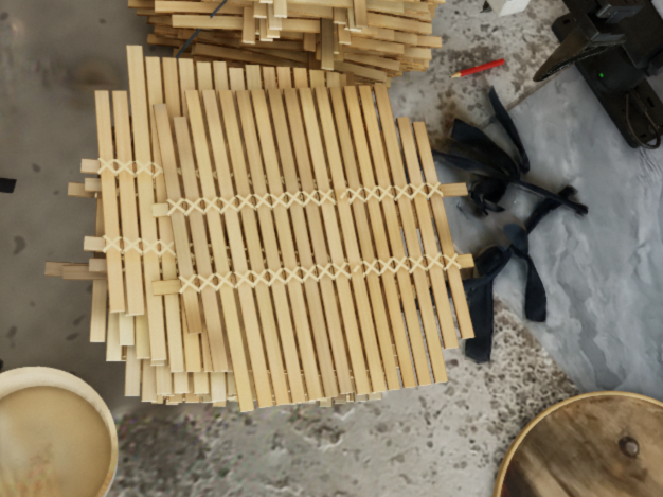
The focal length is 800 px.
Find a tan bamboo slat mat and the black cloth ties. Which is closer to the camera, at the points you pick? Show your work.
Tan bamboo slat mat: at (415, 265), depth ≈ 79.9 cm
Black cloth ties: at (495, 260), depth ≈ 94.0 cm
Comparison: 79.9 < 94.0
Closer to the camera: tan bamboo slat mat
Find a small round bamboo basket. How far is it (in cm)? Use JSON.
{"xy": [58, 475], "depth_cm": 81.3}
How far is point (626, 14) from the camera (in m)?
0.664
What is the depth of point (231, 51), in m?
0.917
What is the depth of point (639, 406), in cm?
91.3
